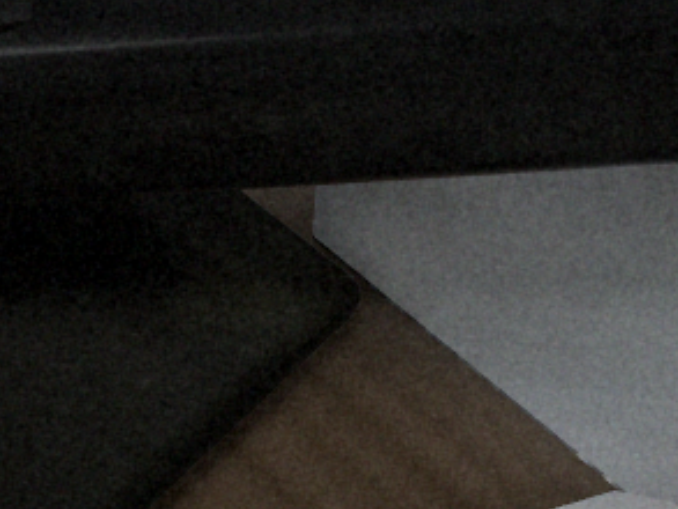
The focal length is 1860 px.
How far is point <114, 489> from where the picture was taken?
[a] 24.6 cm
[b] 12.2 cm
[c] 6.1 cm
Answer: [a]
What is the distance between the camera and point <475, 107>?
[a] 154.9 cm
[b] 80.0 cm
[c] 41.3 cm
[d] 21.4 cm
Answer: [d]
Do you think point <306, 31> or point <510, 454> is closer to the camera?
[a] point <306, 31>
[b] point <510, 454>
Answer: [a]
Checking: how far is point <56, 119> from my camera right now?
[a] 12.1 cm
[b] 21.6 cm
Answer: [b]
